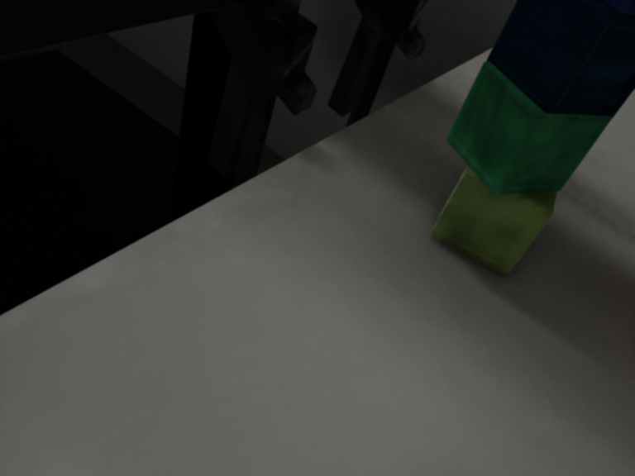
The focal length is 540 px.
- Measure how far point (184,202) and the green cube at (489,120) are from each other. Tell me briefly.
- Looks like 45.2 cm.
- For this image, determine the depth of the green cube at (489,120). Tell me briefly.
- Looks like 29.9 cm.
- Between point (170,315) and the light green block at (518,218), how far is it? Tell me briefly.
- About 20.3 cm.
